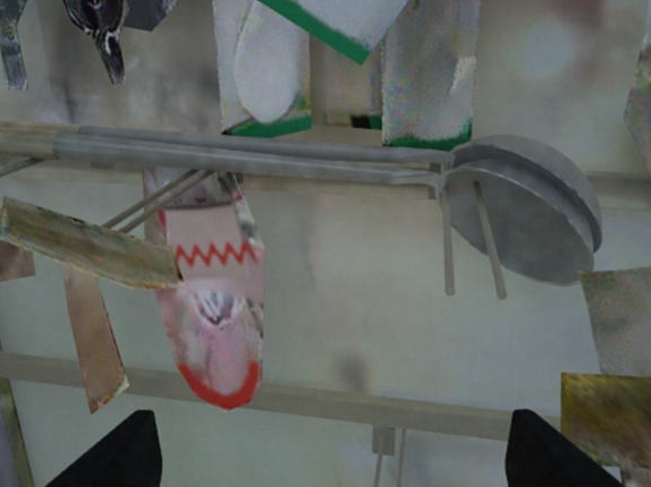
Operator: How far is pixel <510, 174> beyond where the jaws currently end, along the gripper axis?
Robot: 0.293 metres.
Operator: Find the left/right offset of the long-handled utensil seen at <538, 213> relative to the tips of the gripper.
Robot: 0.161 metres to the right.
Operator: How far must you still advance to be level with the long-handled utensil seen at <538, 213>?
Robot: 0.350 metres.
Operator: how far left or right do the fingers have to go to be in line with pixel <510, 174>
Robot: 0.118 metres to the right.
Operator: Distance, please: fingertips to pixel <253, 284>.
Robot: 0.418 metres.
